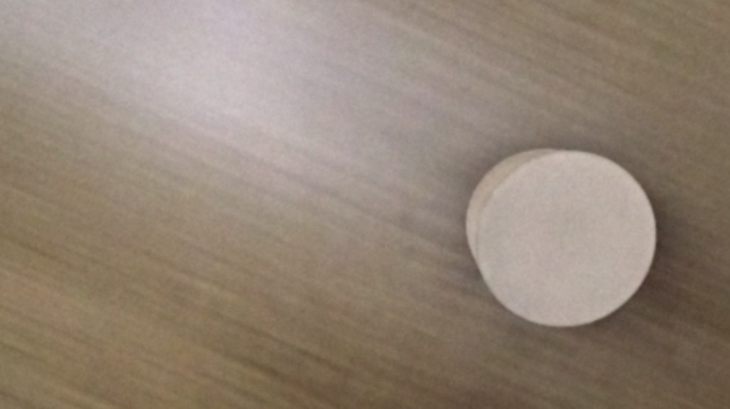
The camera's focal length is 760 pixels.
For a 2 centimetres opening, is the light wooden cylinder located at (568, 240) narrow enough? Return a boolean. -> false
